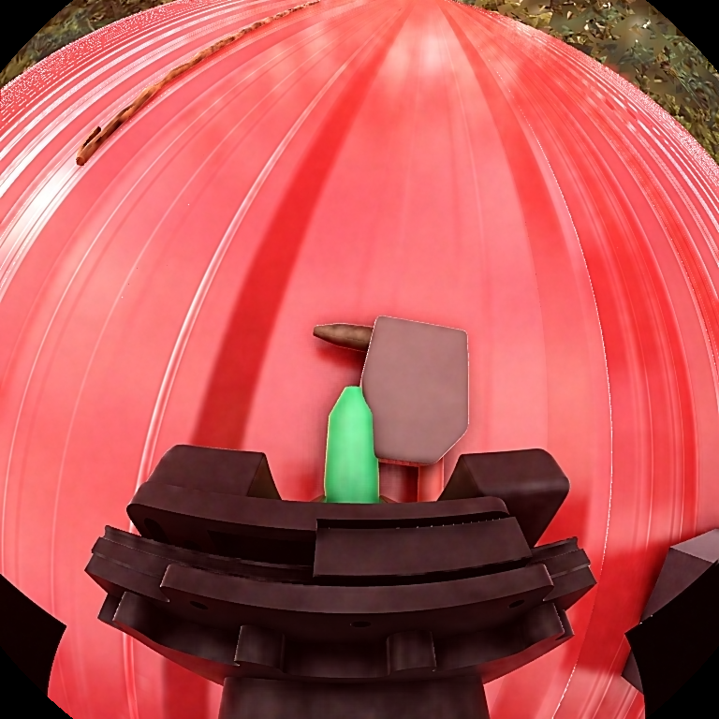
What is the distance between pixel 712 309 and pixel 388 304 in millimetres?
605

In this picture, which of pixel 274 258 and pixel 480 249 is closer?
pixel 274 258

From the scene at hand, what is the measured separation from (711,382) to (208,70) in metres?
0.872

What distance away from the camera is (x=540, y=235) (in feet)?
0.813

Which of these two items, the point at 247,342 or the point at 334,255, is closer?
the point at 247,342

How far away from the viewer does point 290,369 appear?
7.58 inches

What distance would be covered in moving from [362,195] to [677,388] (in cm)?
39.1

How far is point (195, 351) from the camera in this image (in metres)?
0.164

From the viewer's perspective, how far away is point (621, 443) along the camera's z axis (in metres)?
0.192

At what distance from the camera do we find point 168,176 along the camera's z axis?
255 mm

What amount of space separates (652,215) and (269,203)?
1.835 ft

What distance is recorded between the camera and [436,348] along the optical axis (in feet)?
0.569

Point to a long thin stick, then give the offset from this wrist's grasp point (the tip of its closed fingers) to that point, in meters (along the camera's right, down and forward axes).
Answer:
(100, 137), offset (-0.376, -0.401, 0.118)

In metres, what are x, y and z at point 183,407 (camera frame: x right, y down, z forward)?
(-0.096, 0.026, 0.152)

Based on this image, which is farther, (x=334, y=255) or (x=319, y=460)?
(x=334, y=255)

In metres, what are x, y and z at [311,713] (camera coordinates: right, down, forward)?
(-0.007, 0.052, 0.025)

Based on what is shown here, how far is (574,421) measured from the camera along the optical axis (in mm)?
179

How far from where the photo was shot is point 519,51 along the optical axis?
2.397 feet
